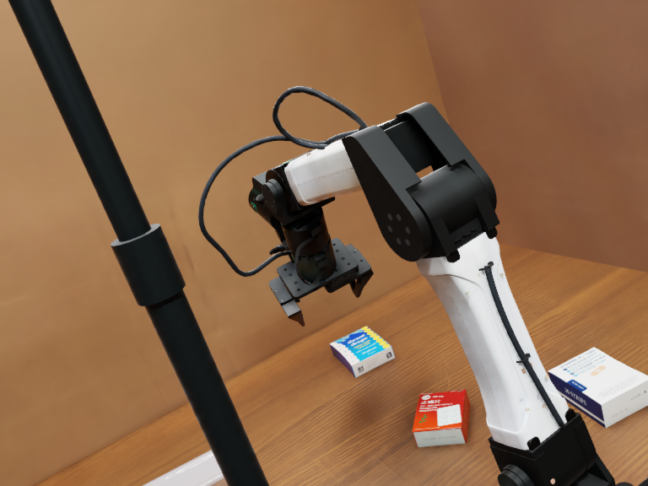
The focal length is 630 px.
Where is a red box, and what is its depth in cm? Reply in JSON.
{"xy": [438, 427], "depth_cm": 86.6}
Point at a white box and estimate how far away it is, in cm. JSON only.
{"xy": [599, 373], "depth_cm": 84.9}
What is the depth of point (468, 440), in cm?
86.6
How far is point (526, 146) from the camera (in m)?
1.244
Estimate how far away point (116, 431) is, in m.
1.176
